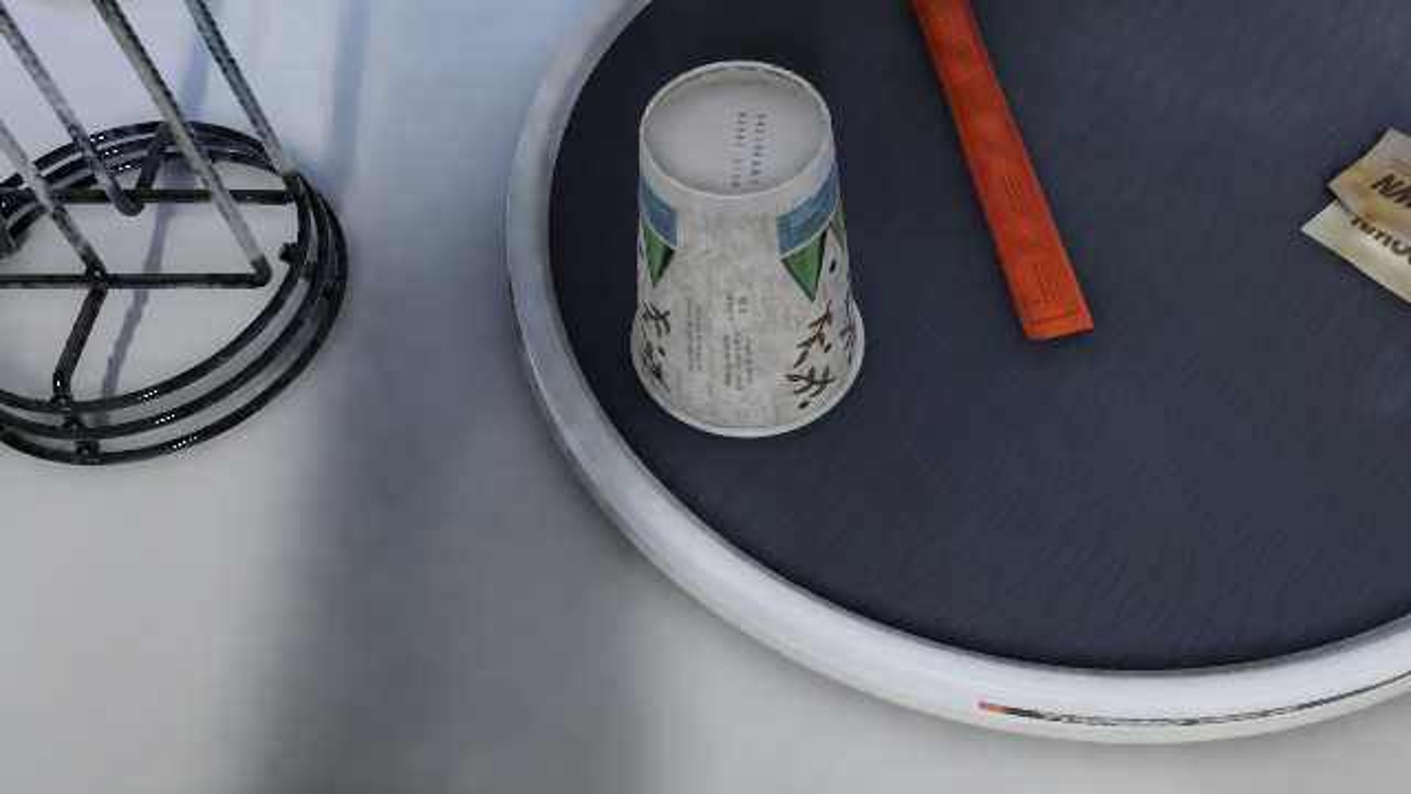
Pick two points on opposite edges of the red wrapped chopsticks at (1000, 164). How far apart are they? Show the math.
Actual size ≈ 2.5 cm
Opposite edges: (972, 175), (1027, 154)
Size in the image = √((1027 - 972)² + (175 - 154)²) = 59 px
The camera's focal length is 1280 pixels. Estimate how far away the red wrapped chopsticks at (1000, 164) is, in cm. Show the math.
Distance from the camera = focal length × actual size / size in the image = 1280 × 2.5 / 59 = 54.2 cm
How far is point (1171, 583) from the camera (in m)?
0.426
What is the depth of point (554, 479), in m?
0.486
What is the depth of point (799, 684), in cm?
43.6
